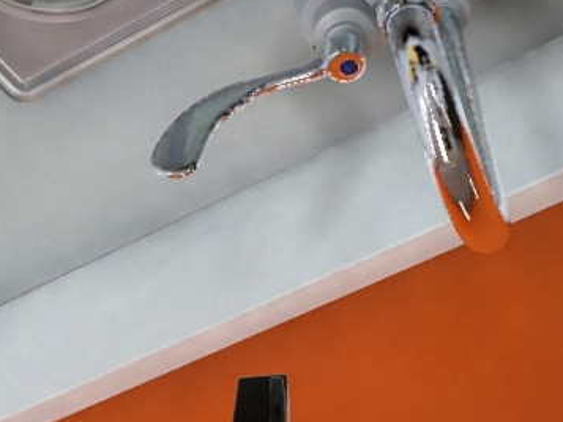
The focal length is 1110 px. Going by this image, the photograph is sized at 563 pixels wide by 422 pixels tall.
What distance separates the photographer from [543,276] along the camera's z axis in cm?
54.0

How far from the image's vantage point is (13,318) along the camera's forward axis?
29.14 inches

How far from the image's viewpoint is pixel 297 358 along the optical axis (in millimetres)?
599

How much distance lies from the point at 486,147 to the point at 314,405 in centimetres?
18.0

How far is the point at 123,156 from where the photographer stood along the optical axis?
67.6 centimetres

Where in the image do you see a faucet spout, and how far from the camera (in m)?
(478, 191), 0.377 m

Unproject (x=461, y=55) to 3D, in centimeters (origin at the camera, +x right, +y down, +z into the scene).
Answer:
(8.3, -7.2, 51.1)

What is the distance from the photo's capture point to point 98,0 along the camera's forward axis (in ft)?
1.984

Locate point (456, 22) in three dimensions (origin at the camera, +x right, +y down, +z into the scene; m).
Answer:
(0.084, -0.091, 0.533)

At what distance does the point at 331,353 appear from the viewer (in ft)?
1.924

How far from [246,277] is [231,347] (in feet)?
0.132

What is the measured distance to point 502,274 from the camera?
0.556 metres

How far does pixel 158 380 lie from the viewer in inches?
25.60
